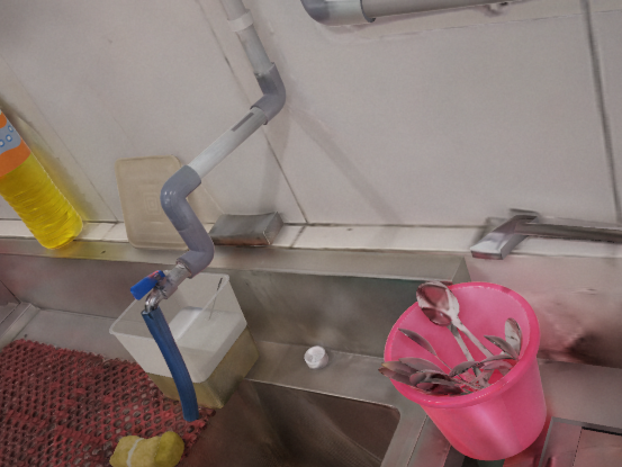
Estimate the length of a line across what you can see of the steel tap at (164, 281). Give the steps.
Real size ≈ 5.9 cm
Edges: (145, 301), (184, 262)
Apparent size = √((184 − 145)² + (301 − 262)²) = 55 px
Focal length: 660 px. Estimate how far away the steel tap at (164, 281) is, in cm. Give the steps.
Depth = focal length × real size ÷ apparent size = 660 × 5.9 ÷ 55 = 70.8 cm
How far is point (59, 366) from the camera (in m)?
1.20
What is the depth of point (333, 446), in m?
1.03
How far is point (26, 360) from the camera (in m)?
1.25
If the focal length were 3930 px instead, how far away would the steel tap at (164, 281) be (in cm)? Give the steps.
Depth = focal length × real size ÷ apparent size = 3930 × 5.9 ÷ 55 = 421.6 cm
